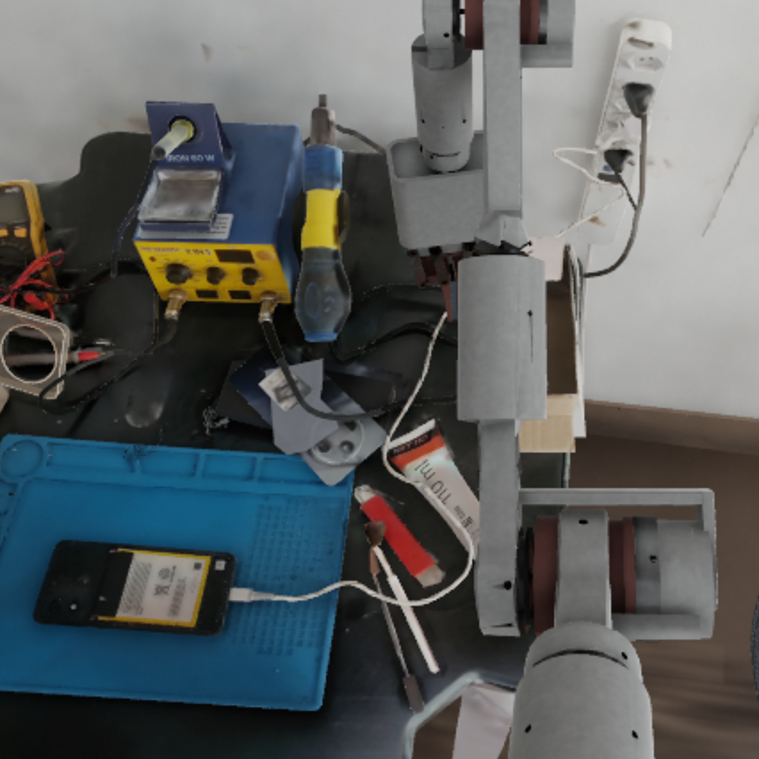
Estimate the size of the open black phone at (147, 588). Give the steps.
Physical size ≈ 21.0 cm
Opposite edges: (42, 581), (274, 597)
Size in the image = √((274 - 42)² + (597 - 581)²) = 233 px
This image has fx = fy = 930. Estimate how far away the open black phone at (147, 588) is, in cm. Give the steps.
Distance = focal length · physical size / size in the image = 930 · 21.0 / 233 = 83.8 cm
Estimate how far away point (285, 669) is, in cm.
81.9
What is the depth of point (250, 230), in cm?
93.9
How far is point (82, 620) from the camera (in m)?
0.83
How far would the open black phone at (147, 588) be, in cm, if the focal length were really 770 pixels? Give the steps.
Distance = focal length · physical size / size in the image = 770 · 21.0 / 233 = 69.4 cm
